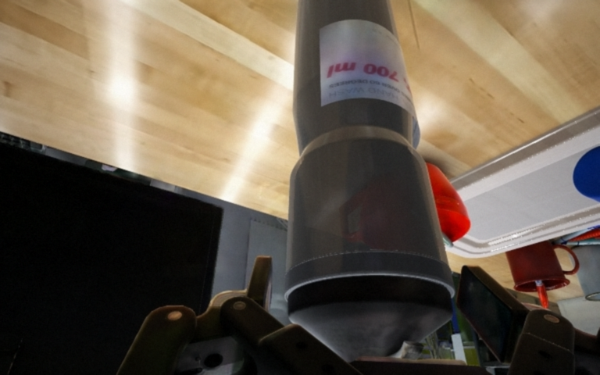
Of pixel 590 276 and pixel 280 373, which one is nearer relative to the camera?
pixel 280 373

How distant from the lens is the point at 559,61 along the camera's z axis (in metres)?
0.303

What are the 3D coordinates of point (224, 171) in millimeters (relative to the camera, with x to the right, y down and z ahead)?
(-105, -22, 464)

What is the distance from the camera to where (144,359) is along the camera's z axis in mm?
81

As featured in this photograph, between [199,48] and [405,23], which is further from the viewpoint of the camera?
[199,48]

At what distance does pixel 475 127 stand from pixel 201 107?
30.8 cm

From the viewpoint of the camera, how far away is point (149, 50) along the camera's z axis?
0.989 ft

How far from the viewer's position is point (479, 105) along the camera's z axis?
0.351 metres

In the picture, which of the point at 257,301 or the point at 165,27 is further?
the point at 165,27

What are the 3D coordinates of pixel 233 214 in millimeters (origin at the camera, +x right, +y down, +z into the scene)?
(-339, 138, 1707)

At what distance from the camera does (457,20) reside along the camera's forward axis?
272mm

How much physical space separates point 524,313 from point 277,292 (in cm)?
198.0

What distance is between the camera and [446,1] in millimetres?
260

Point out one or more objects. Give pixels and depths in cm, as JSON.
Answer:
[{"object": "dark red mug", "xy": [524, 258], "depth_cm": 62.4}]

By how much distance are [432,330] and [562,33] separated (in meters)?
0.294

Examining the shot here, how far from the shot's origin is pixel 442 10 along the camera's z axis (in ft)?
0.871

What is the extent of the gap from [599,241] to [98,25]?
2.760 ft

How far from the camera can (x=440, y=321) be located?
0.412 feet
